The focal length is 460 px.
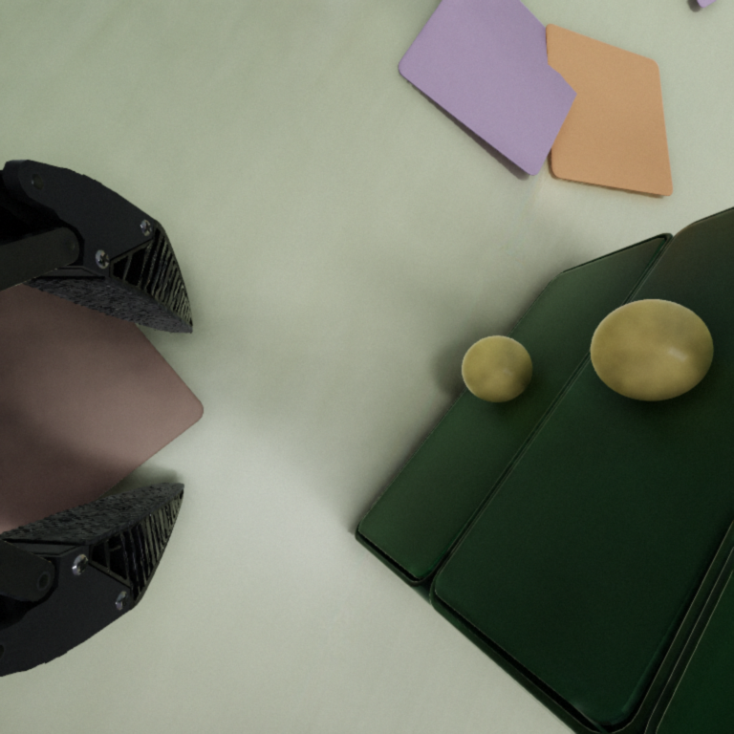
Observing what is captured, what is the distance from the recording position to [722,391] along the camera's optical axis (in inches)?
4.70

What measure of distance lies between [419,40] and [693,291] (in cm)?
19.7

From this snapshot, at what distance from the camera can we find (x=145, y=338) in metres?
0.192

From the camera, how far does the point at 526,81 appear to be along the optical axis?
270mm

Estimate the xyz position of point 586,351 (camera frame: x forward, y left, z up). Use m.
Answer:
(0.185, -0.089, 0.006)

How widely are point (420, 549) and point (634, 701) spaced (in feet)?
0.282

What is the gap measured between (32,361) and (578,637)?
201 millimetres

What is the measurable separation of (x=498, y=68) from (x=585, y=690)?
0.296 metres

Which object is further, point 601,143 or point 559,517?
point 601,143

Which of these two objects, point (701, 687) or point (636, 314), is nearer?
point (701, 687)

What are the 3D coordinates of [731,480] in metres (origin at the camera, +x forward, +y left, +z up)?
(0.100, -0.080, -0.025)

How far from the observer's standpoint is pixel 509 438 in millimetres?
178

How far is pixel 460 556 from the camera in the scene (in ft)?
0.469

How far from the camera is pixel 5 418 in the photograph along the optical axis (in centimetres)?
17.2

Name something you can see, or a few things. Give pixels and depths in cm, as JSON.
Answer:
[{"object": "purple card", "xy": [507, 69], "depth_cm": 26.7}, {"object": "orange card", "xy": [611, 125], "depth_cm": 29.4}]

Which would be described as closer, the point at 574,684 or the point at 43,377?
the point at 574,684

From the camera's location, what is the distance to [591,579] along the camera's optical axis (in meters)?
0.105

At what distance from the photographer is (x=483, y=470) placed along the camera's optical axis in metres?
0.173
